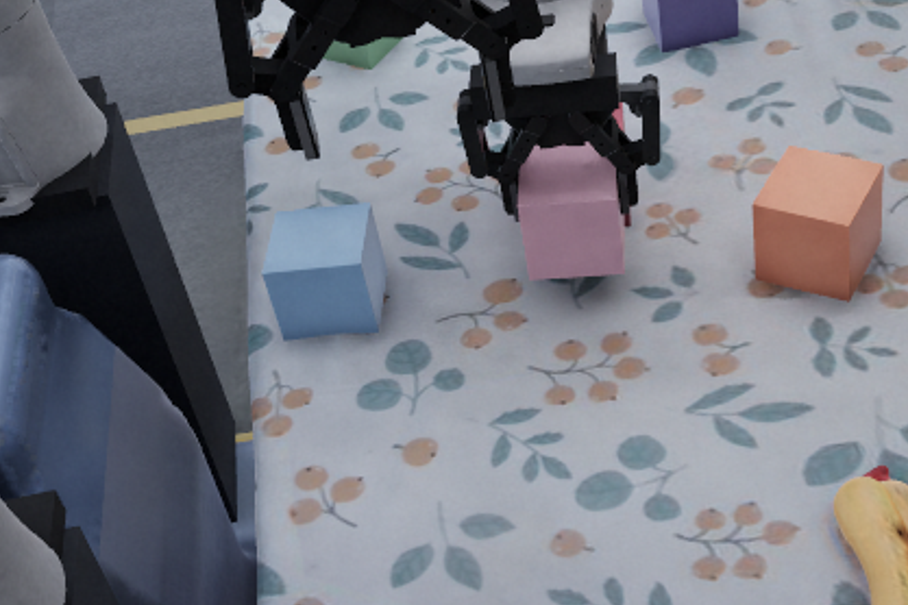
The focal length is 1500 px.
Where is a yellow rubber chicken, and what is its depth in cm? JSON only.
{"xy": [878, 516], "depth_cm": 86.3}
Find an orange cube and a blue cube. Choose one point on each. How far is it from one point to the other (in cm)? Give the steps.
Orange cube: at (837, 214), depth ≈ 101.1 cm
Blue cube: at (340, 270), depth ≈ 104.3 cm
Gap in the image plane ≈ 34.1 cm
Depth gap = 104.3 − 101.1 = 3.2 cm
Straight-line distance = √(gap in the image plane² + depth gap²) = √(34.1² + 3.2²) = 34.2 cm
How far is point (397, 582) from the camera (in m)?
0.913
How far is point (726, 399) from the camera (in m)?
0.992
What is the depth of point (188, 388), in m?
1.430
